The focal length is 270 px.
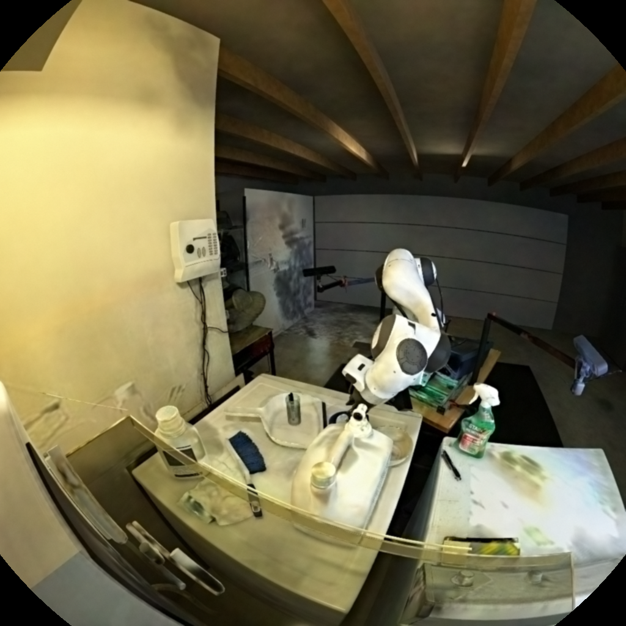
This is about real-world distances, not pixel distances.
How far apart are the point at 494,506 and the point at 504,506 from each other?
3.3 cm

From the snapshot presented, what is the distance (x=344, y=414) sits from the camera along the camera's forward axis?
2.678ft

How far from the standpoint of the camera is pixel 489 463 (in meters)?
0.660

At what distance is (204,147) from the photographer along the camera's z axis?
0.822 m

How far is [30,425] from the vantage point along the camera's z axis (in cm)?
38.0

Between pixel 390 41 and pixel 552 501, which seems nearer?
pixel 552 501

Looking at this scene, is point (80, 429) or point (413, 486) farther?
point (413, 486)

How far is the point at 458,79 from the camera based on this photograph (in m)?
0.956

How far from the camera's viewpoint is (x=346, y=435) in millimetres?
449

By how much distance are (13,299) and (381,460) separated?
2.912ft

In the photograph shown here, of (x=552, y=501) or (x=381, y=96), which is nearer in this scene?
(x=552, y=501)

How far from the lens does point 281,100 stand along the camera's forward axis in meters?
1.233

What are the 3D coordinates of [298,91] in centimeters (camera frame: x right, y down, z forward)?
(-9.5, -140.0, 132.3)

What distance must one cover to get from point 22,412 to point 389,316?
94.7cm

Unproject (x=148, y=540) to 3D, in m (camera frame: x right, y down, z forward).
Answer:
(-0.210, 0.290, 0.214)

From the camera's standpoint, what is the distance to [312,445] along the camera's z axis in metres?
0.503

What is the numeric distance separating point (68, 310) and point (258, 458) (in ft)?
2.122
